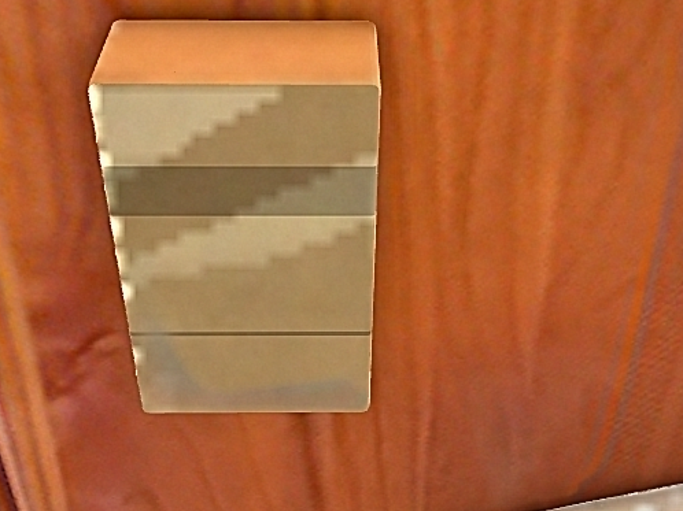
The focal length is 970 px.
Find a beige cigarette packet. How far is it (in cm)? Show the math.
Location: (240, 310)
Edge pixels: (110, 216), (375, 216)
Size in pixels = 375 - 110 = 265 px
Physical size ≈ 5.1 cm
Depth = focal length · physical size / size in pixels = 970 · 5.1 / 265 = 18.7 cm
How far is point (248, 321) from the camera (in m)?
0.203
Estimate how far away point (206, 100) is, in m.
0.171
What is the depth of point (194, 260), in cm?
19.3
